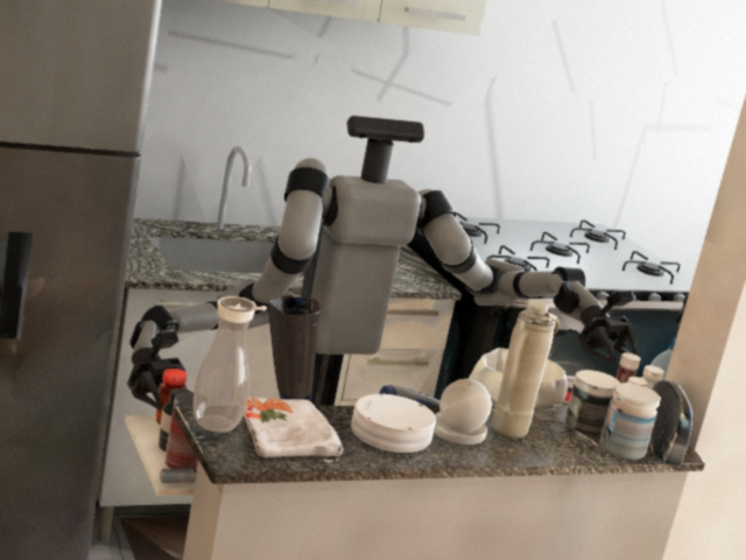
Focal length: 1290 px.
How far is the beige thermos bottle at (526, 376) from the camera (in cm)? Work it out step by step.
True size ≈ 7.5 cm
Edge pixels: (503, 370), (541, 380)
Size in the image = √((541 - 503)² + (380 - 370)²) = 39 px
Distance = focal length · true size / size in the image = 1290 · 7.5 / 39 = 248.1 cm
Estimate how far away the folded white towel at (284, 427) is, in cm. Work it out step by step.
True size ≈ 15.6 cm
Edge pixels: (248, 427), (332, 427)
Size in the image = 332 - 248 = 84 px
Distance = focal length · true size / size in the image = 1290 · 15.6 / 84 = 239.6 cm
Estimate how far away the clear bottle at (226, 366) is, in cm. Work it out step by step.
True size ≈ 20.7 cm
Edge pixels: (213, 431), (235, 323)
Size in the image = √((235 - 213)² + (431 - 323)²) = 110 px
Distance = focal length · true size / size in the image = 1290 · 20.7 / 110 = 242.8 cm
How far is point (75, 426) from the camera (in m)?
3.212
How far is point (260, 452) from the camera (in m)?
2.264
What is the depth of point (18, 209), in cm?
295.4
